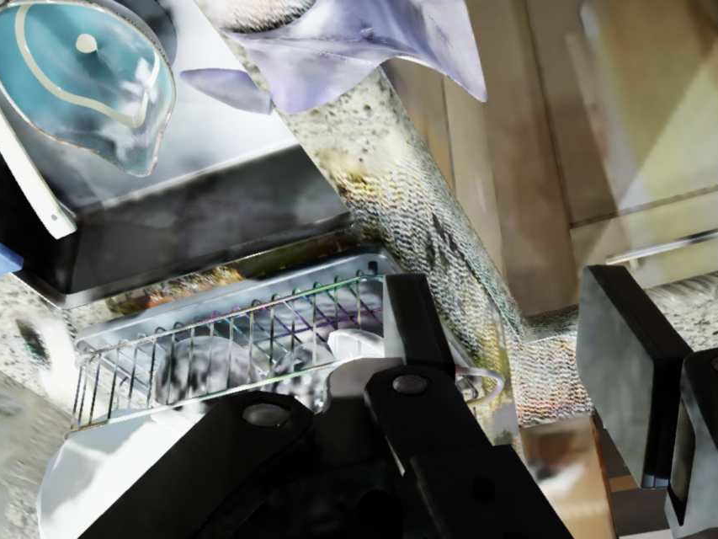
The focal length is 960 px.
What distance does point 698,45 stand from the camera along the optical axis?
1325 millimetres

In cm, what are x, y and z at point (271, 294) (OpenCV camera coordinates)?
(-9.5, 2.7, 104.4)

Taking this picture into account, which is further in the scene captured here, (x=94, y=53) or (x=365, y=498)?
(x=94, y=53)

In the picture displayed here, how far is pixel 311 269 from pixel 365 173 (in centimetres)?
14.4

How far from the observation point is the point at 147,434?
3.545 feet

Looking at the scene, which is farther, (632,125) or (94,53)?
(632,125)

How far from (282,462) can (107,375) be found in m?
1.126

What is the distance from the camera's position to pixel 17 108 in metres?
0.924

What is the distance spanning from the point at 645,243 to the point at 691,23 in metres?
0.364

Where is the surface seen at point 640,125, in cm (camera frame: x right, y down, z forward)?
(37.7, -19.2, 129.2)

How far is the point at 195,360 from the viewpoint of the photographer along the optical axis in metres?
1.001

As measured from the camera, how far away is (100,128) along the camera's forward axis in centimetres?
96.8

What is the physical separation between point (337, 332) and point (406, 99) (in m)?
0.266

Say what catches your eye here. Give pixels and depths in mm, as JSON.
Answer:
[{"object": "purple cloth", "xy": [365, 32], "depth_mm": 775}, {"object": "dish rack", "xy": [275, 314], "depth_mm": 1078}, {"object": "teal bowl", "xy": [82, 90], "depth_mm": 959}]

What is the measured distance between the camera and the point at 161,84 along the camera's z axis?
919 mm

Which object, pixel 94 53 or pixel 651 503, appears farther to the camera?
pixel 651 503

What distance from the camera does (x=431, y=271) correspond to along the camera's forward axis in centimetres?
102.5

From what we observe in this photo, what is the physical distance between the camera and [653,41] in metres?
1.359
